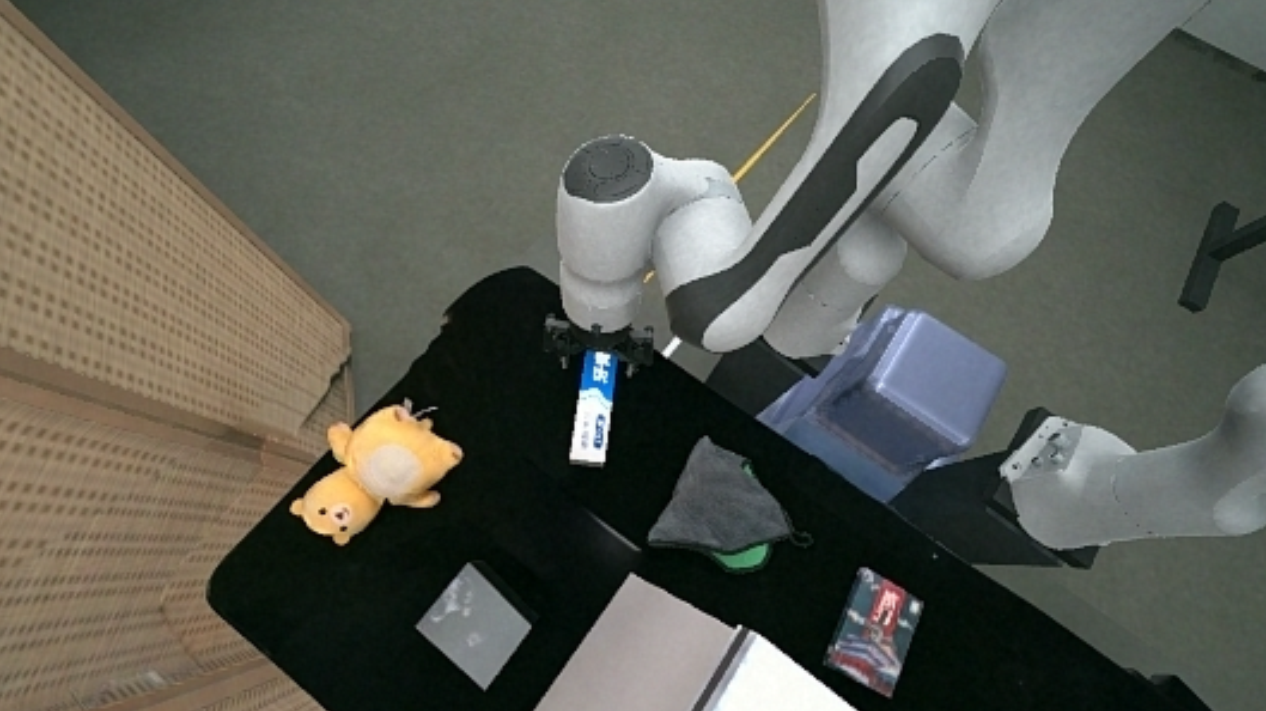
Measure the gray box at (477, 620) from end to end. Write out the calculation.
True span ~ 11.5 cm
Edges: (445, 591), (513, 653)
Span in pixels = sqrt((513 - 445)**2 + (653 - 591)**2) = 92 px
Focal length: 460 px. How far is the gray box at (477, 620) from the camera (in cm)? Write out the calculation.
Depth = focal length * true span / span in pixels = 460 * 11.5 / 92 = 57.5 cm
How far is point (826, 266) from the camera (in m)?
0.616
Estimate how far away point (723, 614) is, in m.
0.683
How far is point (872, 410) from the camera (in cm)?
82.4
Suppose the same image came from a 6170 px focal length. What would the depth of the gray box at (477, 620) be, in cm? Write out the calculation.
Depth = focal length * true span / span in pixels = 6170 * 11.5 / 92 = 771.2 cm
